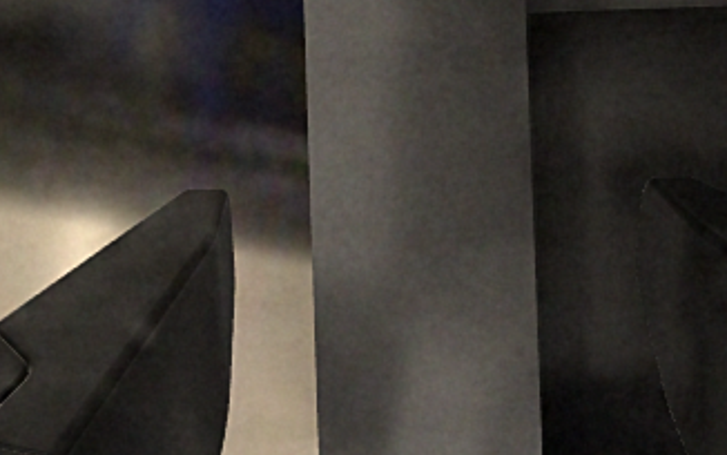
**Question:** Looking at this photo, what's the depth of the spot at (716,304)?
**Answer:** Roughly 9.3 centimeters from the viewpoint.

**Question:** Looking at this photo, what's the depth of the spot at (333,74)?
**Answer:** Roughly 10.6 centimeters from the viewpoint.

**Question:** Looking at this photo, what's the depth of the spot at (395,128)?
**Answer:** Roughly 10.7 centimeters from the viewpoint.

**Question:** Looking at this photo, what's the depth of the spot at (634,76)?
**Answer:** Roughly 12.3 centimeters from the viewpoint.

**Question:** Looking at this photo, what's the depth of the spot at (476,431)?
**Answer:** Roughly 10.7 centimeters from the viewpoint.

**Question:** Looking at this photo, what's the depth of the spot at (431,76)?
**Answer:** Roughly 10.6 centimeters from the viewpoint.

